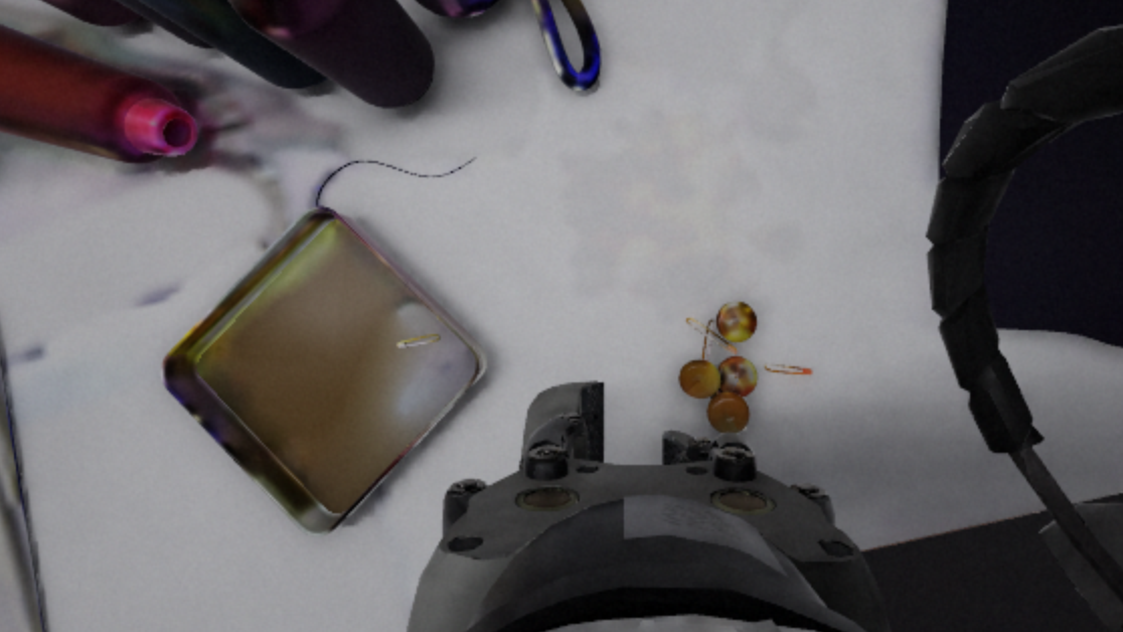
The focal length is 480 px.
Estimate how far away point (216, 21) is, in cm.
18.6
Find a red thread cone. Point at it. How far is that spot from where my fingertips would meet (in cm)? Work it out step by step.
Where the fingertips would meet: pixel (632, 451), depth: about 19.3 cm
Red thread cone: pixel (121, 129), depth: about 21.6 cm
Forward = object depth - fingertip depth = 21.6 - 19.3 = 2.3 cm
Right of the fingertips: about -23.0 cm
Down from the fingertips: about -13.6 cm
Straight-line distance = sqrt(forward^2 + right^2 + down^2) = sqrt(2.3^2 + (-23.0)^2 + (-13.6)^2) = 26.8 cm
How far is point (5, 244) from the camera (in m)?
0.249
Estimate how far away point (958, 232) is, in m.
0.060
